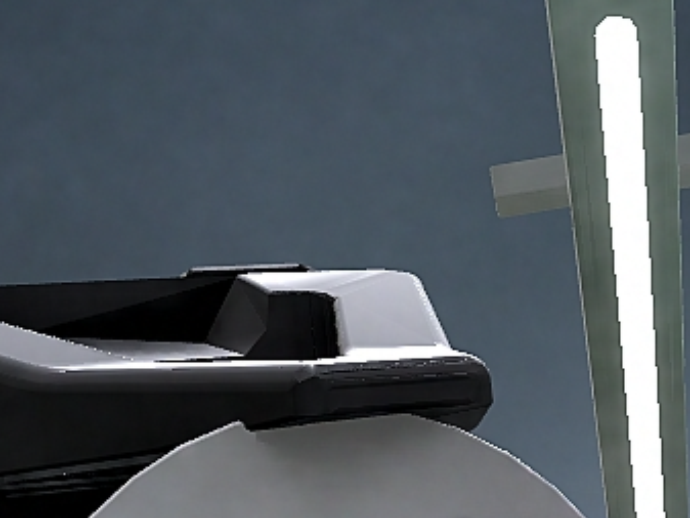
Along the camera's viewing axis, the spot at pixel (x=600, y=203) is one hundred thirty-seven centimetres out.
Of the spot at pixel (x=508, y=461) and the spot at pixel (x=566, y=84), the camera is closer to the spot at pixel (x=508, y=461).
The spot at pixel (x=351, y=279) has a depth from the camera of twenty centimetres.
Of the spot at pixel (x=332, y=304) and the spot at pixel (x=566, y=127), the more remote from the camera is the spot at pixel (x=566, y=127).
